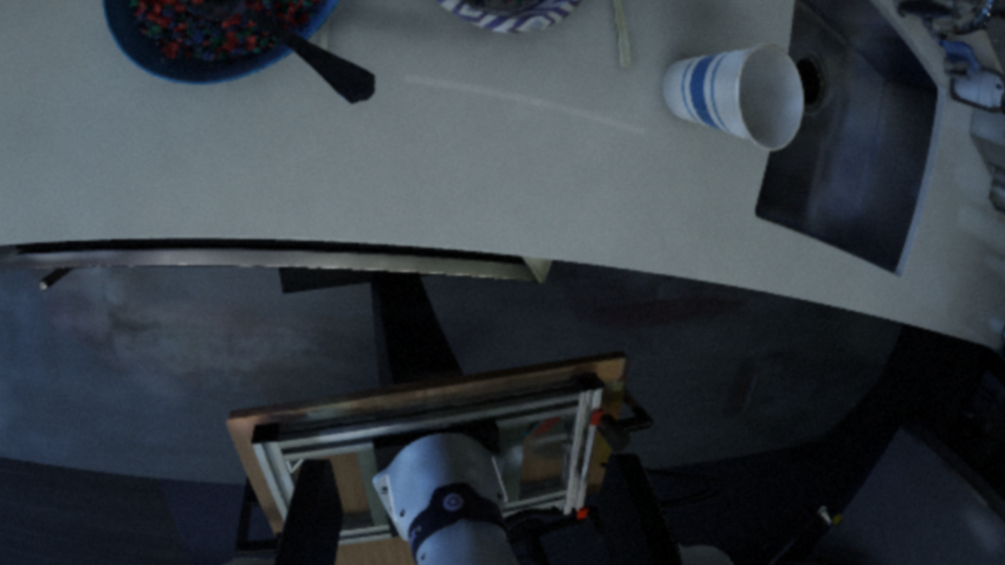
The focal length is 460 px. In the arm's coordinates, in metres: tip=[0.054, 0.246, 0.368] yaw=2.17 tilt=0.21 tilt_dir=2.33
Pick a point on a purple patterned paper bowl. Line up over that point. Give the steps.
Purple patterned paper bowl: at (515, 18)
Where the gripper would land: (384, 207)
Gap right in the picture ~ 0.095 m
Gap up in the picture ~ 0.154 m
Picture right, in the arm's axes = (cos(yaw), sin(yaw)) = (cos(2.17), sin(2.17)) = (-0.564, 0.826)
Picture up, in the arm's axes = (-sin(yaw), cos(yaw)) = (-0.826, -0.564)
Move = gap right * picture right + gap up * picture up = 0.095 * (-0.564, 0.826) + 0.154 * (-0.826, -0.564) = (-0.181, -0.008) m
New position = tip + move = (0.054, 0.246) + (-0.181, -0.008) = (-0.127, 0.238) m
Distance to move = sqrt((-0.181)**2 + (-0.008)**2) = 0.181 m
Lined up before moving (within 0.02 m)? 0.181 >= 0.02, so no
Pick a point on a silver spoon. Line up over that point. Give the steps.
Silver spoon: at (219, 7)
Where the gripper would land: (384, 207)
Gap right in the picture ~ -0.117 m
Gap up in the picture ~ 0.172 m
Picture right, in the arm's axes = (cos(yaw), sin(yaw)) = (cos(2.17), sin(2.17)) = (-0.564, 0.826)
Picture up, in the arm's axes = (-sin(yaw), cos(yaw)) = (-0.826, -0.564)
Move = gap right * picture right + gap up * picture up = -0.117 * (-0.564, 0.826) + 0.172 * (-0.826, -0.564) = (-0.076, -0.194) m
New position = tip + move = (0.054, 0.246) + (-0.076, -0.194) = (-0.022, 0.052) m
Distance to move = sqrt((-0.076)**2 + (-0.194)**2) = 0.208 m
Lined up before moving (within 0.02 m)? 0.208 >= 0.02, so no
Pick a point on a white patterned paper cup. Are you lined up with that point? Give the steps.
White patterned paper cup: at (773, 106)
Where the gripper would land: (384, 207)
Gap right in the picture ~ 0.324 m
Gap up in the picture ~ 0.119 m
Picture right, in the arm's axes = (cos(yaw), sin(yaw)) = (cos(2.17), sin(2.17)) = (-0.564, 0.826)
Picture up, in the arm's axes = (-sin(yaw), cos(yaw)) = (-0.826, -0.564)
Move = gap right * picture right + gap up * picture up = 0.324 * (-0.564, 0.826) + 0.119 * (-0.826, -0.564) = (-0.281, 0.201) m
New position = tip + move = (0.054, 0.246) + (-0.281, 0.201) = (-0.227, 0.447) m
Distance to move = sqrt((-0.281)**2 + 0.201**2) = 0.345 m
Lined up (within 0.02 m)? 0.345 >= 0.02, so no
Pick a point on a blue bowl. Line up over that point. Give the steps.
Blue bowl: at (136, 38)
Where the gripper would land: (384, 207)
Gap right in the picture ~ -0.176 m
Gap up in the picture ~ 0.159 m
Picture right, in the arm's axes = (cos(yaw), sin(yaw)) = (cos(2.17), sin(2.17)) = (-0.564, 0.826)
Picture up, in the arm's axes = (-sin(yaw), cos(yaw)) = (-0.826, -0.564)
Move = gap right * picture right + gap up * picture up = -0.176 * (-0.564, 0.826) + 0.159 * (-0.826, -0.564) = (-0.032, -0.235) m
New position = tip + move = (0.054, 0.246) + (-0.032, -0.235) = (0.022, 0.011) m
Distance to move = sqrt((-0.032)**2 + (-0.235)**2) = 0.237 m
Lined up before moving (within 0.02 m)? 0.237 >= 0.02, so no
